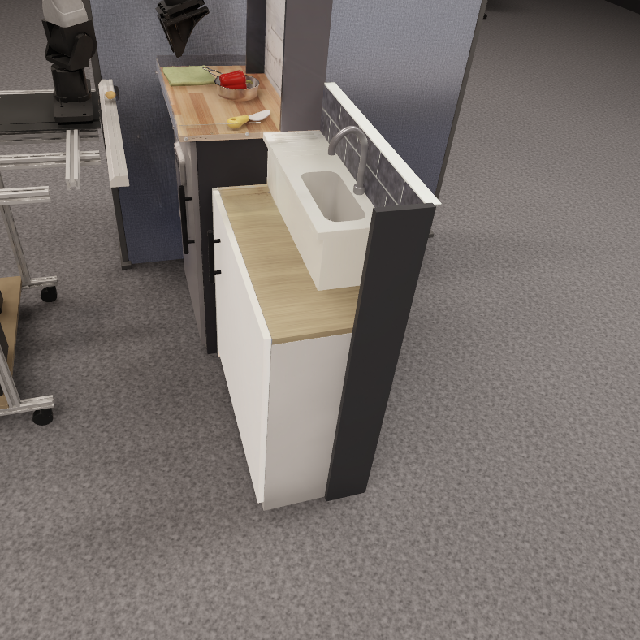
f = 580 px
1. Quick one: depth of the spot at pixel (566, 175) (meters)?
~2.53 meters
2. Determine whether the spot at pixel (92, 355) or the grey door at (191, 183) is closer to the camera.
The grey door at (191, 183)
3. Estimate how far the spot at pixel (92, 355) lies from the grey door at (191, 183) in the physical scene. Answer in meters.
~0.56 meters
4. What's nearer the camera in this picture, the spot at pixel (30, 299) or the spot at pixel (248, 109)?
The spot at pixel (248, 109)
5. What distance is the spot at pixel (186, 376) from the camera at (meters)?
~1.46 meters
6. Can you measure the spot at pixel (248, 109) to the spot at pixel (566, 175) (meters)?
~1.78 meters
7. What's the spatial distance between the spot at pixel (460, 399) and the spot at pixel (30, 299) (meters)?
~1.20 meters
